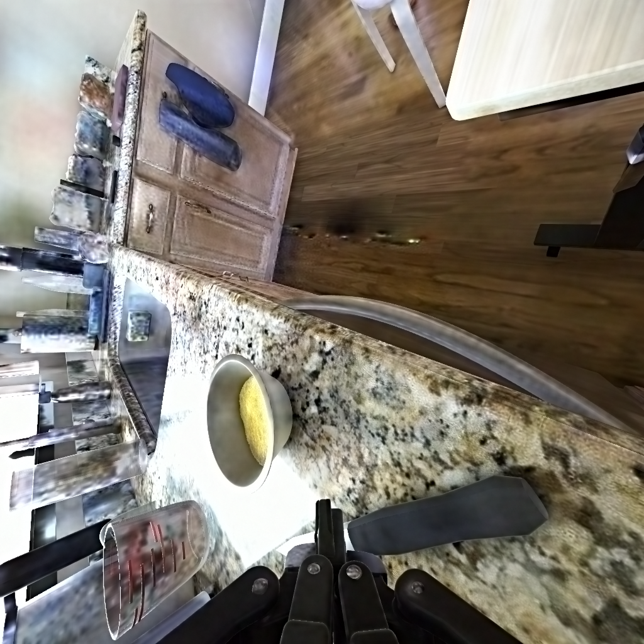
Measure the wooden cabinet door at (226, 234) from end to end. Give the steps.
Real size ≈ 55.6 cm
Edge pixels: (173, 223), (271, 245)
Size in the image = sqrt((271 - 173)^2 + (245 - 223)^2) = 100 px
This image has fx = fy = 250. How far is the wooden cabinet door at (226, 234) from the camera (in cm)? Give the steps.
Depth = focal length * real size / size in the image = 250 * 55.6 / 100 = 139.0 cm
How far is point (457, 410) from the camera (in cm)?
16.7
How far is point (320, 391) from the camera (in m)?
0.249
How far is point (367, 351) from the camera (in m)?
0.218
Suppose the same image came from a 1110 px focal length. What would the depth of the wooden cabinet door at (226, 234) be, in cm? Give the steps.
Depth = focal length * real size / size in the image = 1110 * 55.6 / 100 = 617.2 cm
